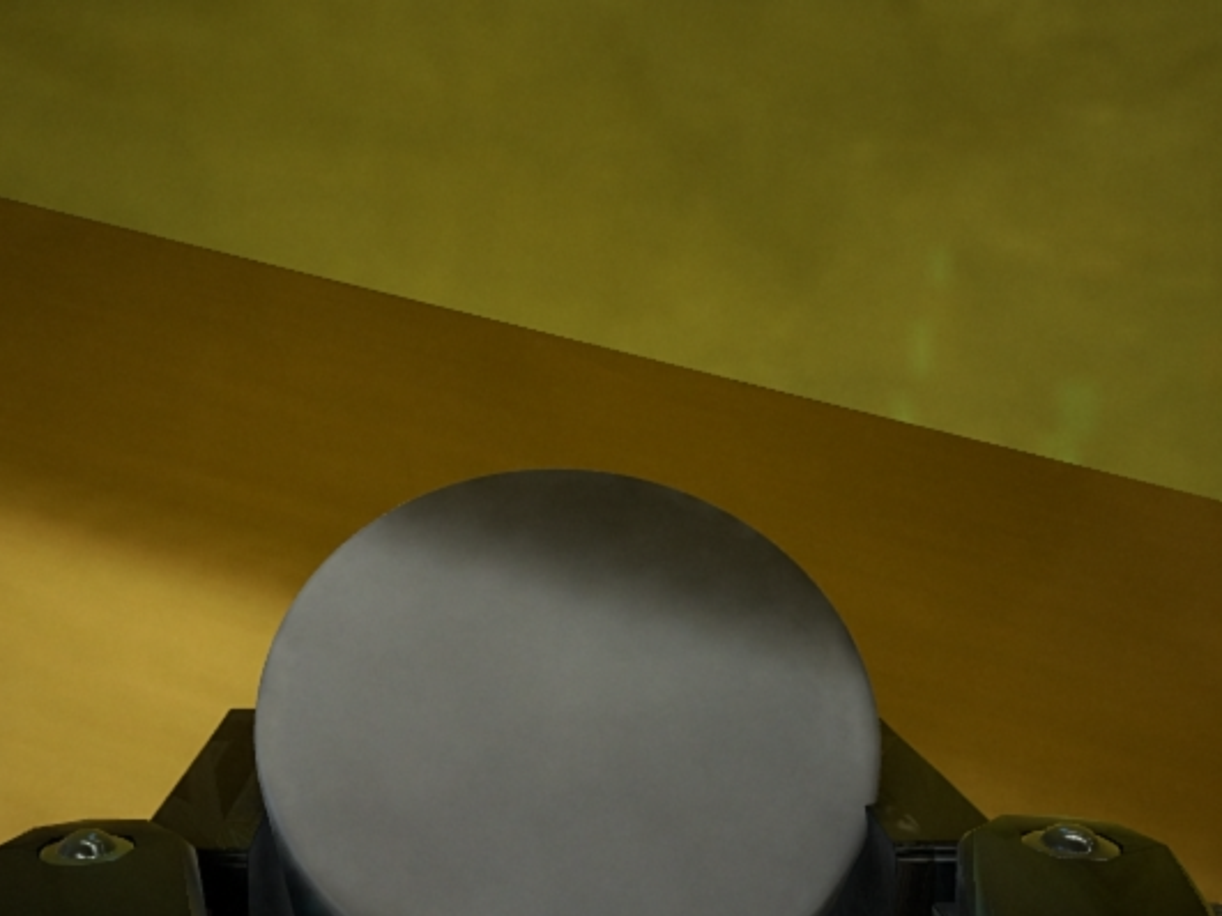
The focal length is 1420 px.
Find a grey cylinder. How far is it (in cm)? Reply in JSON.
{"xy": [650, 799], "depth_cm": 9.3}
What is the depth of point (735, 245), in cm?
19.5
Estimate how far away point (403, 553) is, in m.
0.105
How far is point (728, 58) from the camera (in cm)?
17.4
